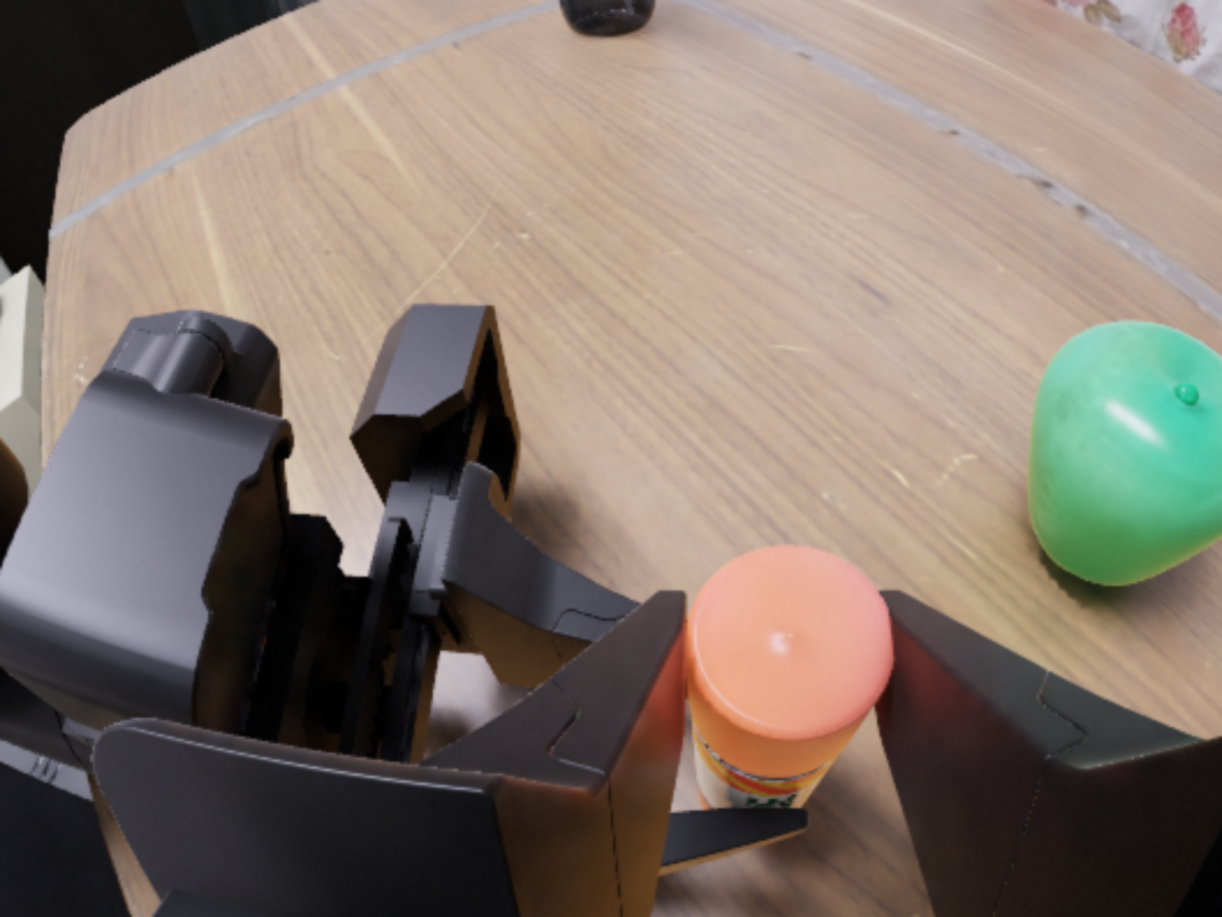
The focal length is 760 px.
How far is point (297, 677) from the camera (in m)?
0.12
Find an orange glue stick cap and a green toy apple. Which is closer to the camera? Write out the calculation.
Orange glue stick cap: pixel (813, 656), depth ≈ 9.0 cm
Green toy apple: pixel (1105, 487), depth ≈ 16.5 cm
Comparison: 9.0 < 16.5
Closer: orange glue stick cap
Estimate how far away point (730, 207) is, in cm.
32.1
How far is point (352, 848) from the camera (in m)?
0.03
